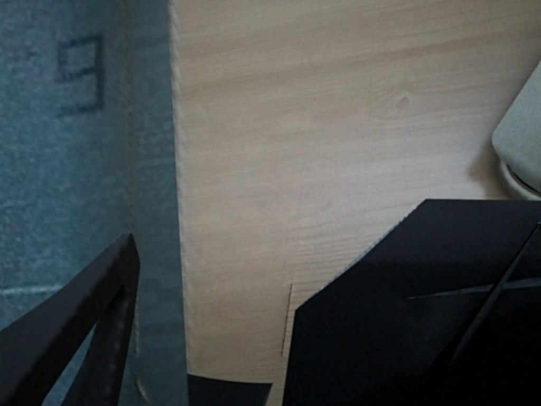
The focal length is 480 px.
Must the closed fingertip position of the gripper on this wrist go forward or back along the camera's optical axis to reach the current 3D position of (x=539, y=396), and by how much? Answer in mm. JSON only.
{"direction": "back", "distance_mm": 115}

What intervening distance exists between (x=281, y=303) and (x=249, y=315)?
0.023 metres

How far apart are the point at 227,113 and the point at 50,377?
10.94 inches

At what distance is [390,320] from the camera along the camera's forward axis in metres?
0.018

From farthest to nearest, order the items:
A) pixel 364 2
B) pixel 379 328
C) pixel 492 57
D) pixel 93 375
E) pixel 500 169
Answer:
pixel 364 2 → pixel 492 57 → pixel 500 169 → pixel 93 375 → pixel 379 328

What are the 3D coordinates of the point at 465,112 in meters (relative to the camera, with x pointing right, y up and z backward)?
(0.129, 0.060, -0.316)

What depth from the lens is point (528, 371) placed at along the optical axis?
1.5 cm

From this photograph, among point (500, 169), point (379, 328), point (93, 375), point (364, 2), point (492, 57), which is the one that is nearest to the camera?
point (379, 328)

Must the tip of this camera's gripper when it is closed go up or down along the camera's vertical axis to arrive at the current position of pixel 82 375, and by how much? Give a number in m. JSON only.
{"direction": "down", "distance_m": 0.031}

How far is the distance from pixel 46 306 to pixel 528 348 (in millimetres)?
103

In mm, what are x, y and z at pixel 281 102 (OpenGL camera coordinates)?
(8, 73, -344)

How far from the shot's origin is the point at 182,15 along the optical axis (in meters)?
0.377

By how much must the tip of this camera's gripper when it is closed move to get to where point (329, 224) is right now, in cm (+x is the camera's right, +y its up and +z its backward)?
(3.0, -0.1, -17.6)

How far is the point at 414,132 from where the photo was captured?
1.051ft

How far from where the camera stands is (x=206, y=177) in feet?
1.126

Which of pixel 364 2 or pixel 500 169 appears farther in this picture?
pixel 364 2

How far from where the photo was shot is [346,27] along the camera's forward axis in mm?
347

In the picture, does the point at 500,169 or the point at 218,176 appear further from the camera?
the point at 218,176

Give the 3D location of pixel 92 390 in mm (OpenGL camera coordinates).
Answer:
(-45, -48, -122)

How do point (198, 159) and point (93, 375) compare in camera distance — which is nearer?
point (93, 375)

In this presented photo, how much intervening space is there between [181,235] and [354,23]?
0.197 m

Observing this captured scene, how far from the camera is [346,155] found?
326 millimetres

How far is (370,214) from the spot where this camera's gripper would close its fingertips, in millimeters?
181

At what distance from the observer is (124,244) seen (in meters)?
0.130

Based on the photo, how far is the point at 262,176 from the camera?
0.335m

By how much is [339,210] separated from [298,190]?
0.104ft

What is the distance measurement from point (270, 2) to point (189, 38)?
0.068 m
